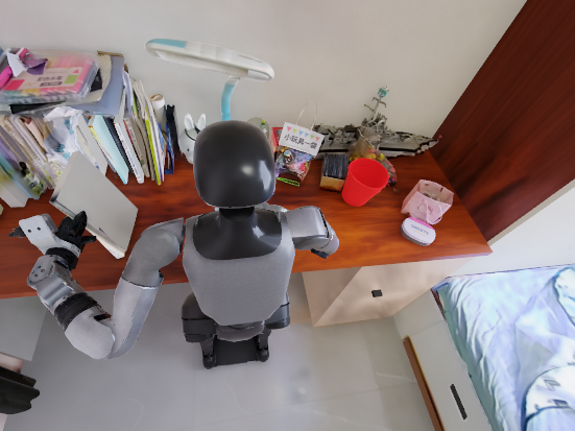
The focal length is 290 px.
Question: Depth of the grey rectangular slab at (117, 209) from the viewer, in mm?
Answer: ~798 mm

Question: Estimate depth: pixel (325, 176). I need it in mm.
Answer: ~1018 mm

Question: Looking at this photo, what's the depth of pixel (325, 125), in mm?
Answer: ~1109 mm

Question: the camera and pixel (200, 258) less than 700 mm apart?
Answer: yes

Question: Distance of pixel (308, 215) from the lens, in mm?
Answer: ~553 mm

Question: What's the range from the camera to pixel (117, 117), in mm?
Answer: ~796 mm

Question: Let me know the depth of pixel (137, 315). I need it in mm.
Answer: ~486 mm

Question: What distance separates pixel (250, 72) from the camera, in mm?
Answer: ~720 mm

